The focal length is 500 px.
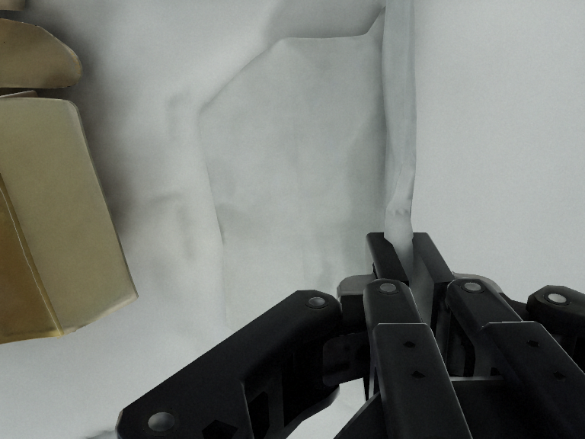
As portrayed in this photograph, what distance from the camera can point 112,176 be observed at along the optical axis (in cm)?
26.7

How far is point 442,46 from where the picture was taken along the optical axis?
242 mm

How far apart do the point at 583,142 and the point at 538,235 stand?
0.053m

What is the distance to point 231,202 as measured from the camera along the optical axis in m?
0.269

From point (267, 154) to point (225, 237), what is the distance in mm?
53

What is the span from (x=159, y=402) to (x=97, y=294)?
0.167 m

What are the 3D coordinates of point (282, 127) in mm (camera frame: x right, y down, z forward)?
(-5, -46, 251)

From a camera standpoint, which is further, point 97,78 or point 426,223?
point 426,223

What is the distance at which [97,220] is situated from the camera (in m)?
0.224

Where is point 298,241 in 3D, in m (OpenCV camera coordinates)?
(0.004, 0.012, 0.276)

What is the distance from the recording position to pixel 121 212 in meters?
0.274

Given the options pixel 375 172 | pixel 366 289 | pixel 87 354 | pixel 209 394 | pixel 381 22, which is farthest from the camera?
pixel 87 354

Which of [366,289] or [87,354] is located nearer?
[366,289]

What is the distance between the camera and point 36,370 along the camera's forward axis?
0.311m

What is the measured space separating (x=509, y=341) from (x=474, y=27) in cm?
18.7

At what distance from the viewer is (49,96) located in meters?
0.252

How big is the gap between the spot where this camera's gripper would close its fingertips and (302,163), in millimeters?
101

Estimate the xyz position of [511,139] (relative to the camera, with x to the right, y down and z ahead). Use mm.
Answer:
(112, -41, 257)

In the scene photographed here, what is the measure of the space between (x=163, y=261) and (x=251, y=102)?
0.337 ft

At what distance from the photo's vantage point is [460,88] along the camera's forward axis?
24.9 centimetres

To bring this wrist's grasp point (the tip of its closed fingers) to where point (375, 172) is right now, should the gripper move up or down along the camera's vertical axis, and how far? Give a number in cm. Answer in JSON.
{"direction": "up", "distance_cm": 3.7}

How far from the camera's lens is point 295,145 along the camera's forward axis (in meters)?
0.255

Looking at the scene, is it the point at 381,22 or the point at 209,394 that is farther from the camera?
the point at 381,22

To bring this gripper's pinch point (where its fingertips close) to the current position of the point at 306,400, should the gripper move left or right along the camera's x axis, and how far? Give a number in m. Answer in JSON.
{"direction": "left", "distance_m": 0.031}

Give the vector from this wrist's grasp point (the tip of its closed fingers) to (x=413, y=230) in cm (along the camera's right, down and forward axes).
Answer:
(3.2, -0.7, 10.4)

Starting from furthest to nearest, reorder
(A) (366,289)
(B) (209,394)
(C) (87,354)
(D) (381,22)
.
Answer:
(C) (87,354), (D) (381,22), (A) (366,289), (B) (209,394)

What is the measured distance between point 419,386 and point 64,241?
0.622 feet
